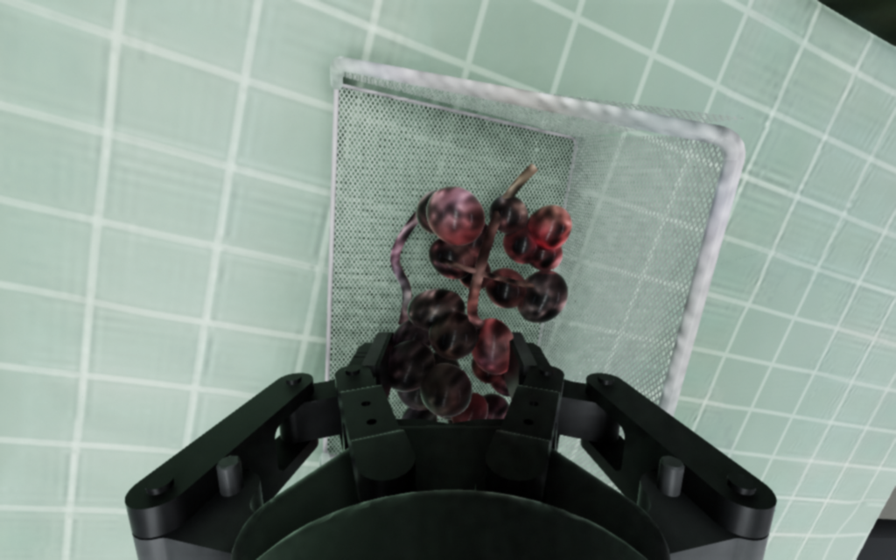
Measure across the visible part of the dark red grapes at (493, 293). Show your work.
Real size: about 7.3 cm
Opposite edges: (402, 292), (568, 294)
Size in pixels = sqrt((568 - 402)^2 + (294 - 292)^2) = 166 px
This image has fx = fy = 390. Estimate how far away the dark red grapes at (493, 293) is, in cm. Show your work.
Distance from the camera = focal length * real size / size in pixels = 390 * 7.3 / 166 = 17.2 cm
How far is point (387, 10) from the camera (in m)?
0.180
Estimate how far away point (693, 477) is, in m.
0.088
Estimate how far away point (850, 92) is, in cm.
25.2
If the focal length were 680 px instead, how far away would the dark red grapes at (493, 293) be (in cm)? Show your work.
Distance from the camera = focal length * real size / size in pixels = 680 * 7.3 / 166 = 29.9 cm
